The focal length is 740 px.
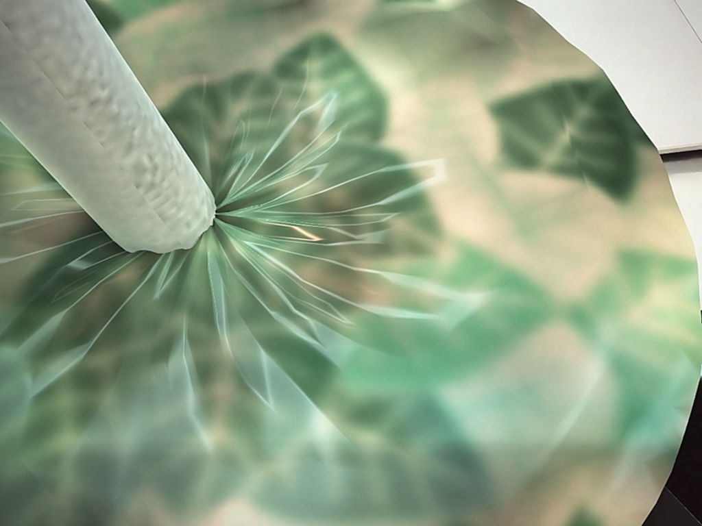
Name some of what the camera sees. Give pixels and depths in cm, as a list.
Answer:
- white straw (144, 192): 6.3 cm

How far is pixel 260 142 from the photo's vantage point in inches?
3.07

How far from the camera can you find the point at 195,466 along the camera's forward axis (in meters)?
0.06

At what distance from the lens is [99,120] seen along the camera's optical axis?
56mm

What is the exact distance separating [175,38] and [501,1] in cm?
3.9

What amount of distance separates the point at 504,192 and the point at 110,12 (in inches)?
2.01

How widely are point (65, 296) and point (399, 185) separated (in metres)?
0.03

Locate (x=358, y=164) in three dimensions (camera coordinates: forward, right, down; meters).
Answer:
(0.076, 0.001, -0.010)

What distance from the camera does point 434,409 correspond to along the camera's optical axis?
6.0 cm

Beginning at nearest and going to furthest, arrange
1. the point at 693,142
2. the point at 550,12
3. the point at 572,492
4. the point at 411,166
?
the point at 572,492
the point at 411,166
the point at 693,142
the point at 550,12

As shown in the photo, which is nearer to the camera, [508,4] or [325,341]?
[325,341]

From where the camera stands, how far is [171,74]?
83 millimetres

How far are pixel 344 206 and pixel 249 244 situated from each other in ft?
0.03

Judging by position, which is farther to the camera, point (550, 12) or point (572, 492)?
point (550, 12)

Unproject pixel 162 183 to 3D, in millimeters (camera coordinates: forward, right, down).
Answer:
(64, -16, -7)

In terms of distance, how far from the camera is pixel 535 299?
0.218 ft

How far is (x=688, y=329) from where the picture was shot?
0.212ft

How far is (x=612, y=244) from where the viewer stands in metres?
0.07
